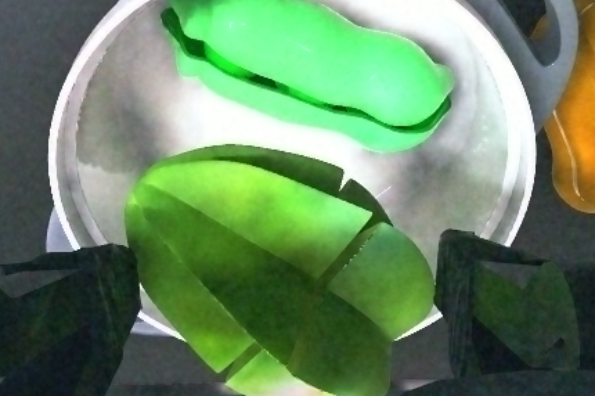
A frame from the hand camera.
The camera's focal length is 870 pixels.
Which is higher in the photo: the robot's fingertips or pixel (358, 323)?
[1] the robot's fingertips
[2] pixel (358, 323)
[1] the robot's fingertips
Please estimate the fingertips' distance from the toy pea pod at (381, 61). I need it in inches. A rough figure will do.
3 inches
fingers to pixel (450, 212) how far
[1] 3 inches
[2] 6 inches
[1] 3 inches
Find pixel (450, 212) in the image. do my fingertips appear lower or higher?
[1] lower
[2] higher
[1] lower
